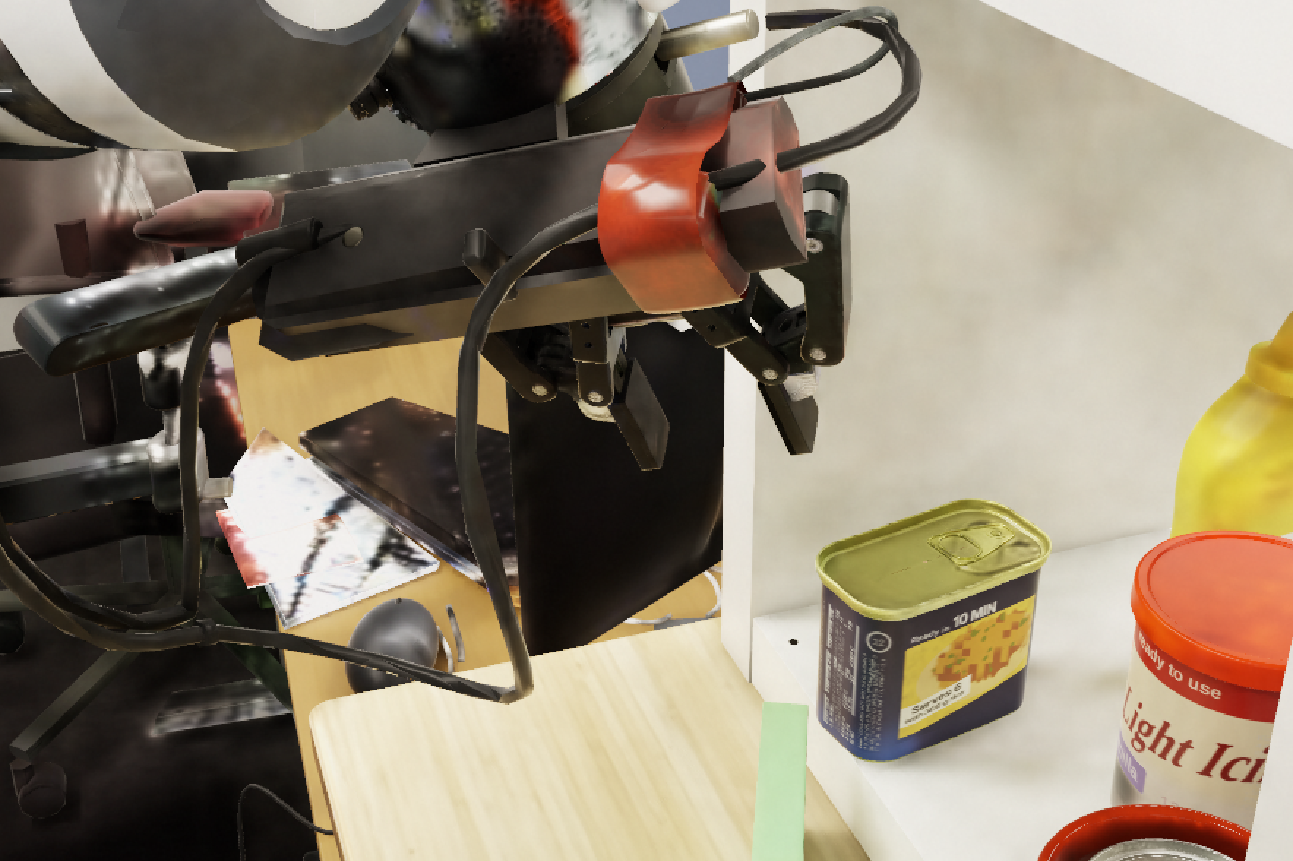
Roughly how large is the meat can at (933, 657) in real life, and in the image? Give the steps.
Physical span ~ 10.2 cm
Edge pixels: (932, 509), (935, 745)
Span in pixels = sqrt((935 - 932)**2 + (745 - 509)**2) = 236 px
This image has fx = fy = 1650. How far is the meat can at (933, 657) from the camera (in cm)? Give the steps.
Distance = focal length * physical span / span in pixels = 1650 * 10.2 / 236 = 71.3 cm
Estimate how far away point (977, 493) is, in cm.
80.6
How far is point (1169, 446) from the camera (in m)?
0.837
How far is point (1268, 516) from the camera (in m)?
0.692
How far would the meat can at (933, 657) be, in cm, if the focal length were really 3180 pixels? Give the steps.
Distance = focal length * physical span / span in pixels = 3180 * 10.2 / 236 = 137.4 cm
